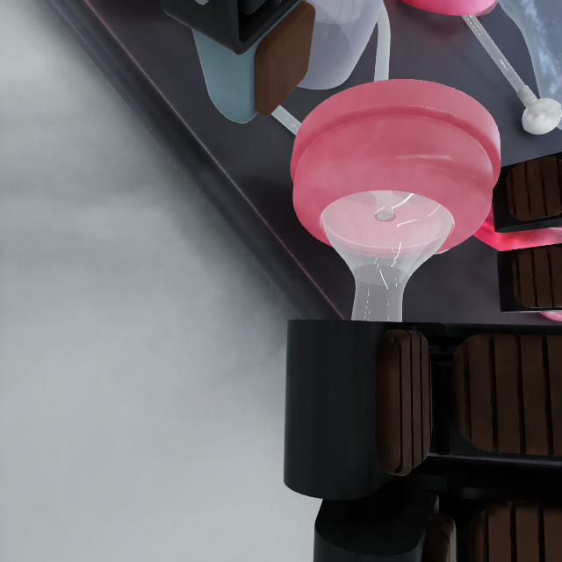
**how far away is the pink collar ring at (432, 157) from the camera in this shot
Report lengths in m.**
0.094

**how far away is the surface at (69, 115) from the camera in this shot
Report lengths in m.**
0.128

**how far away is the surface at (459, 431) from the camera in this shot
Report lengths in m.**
0.064

